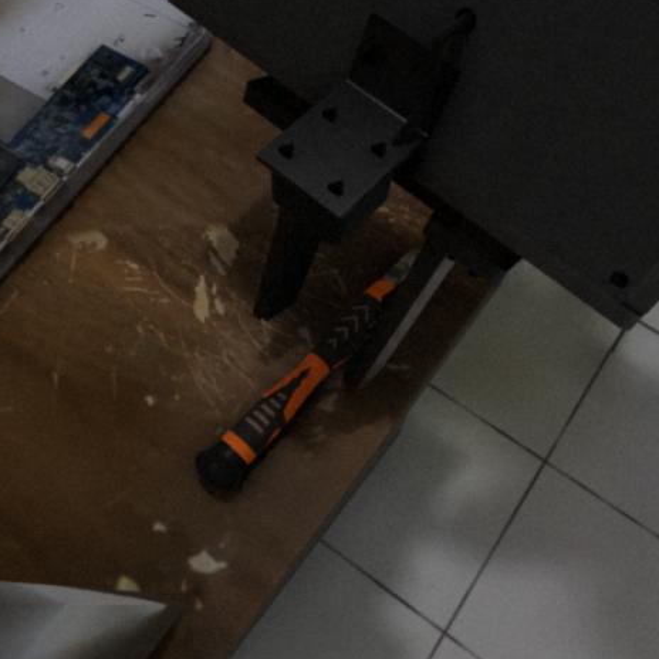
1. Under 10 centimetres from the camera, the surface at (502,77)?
No.
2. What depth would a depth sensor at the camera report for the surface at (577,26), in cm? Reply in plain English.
That's 14.1 centimetres.
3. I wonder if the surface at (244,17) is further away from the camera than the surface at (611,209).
Yes.
